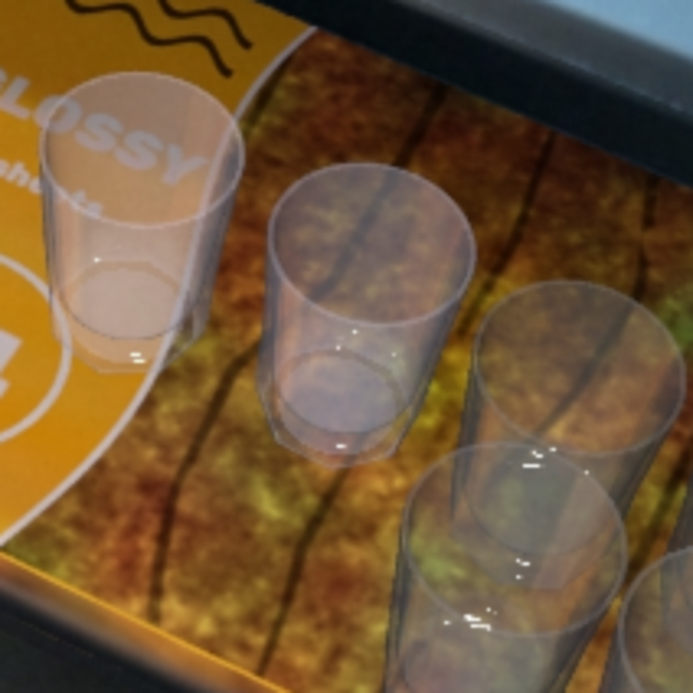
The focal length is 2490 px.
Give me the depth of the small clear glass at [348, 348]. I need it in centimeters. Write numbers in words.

sixty centimetres

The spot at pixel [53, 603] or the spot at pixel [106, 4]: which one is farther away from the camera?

the spot at pixel [106, 4]

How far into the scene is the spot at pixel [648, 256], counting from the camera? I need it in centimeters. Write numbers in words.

seventy centimetres

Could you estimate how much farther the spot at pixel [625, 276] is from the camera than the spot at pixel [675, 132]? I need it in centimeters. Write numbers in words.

thirty-two centimetres

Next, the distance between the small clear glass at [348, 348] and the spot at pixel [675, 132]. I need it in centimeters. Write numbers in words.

twenty-three centimetres

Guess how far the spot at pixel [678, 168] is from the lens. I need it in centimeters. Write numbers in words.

thirty-nine centimetres

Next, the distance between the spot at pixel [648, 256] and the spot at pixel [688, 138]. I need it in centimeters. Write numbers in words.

thirty-two centimetres

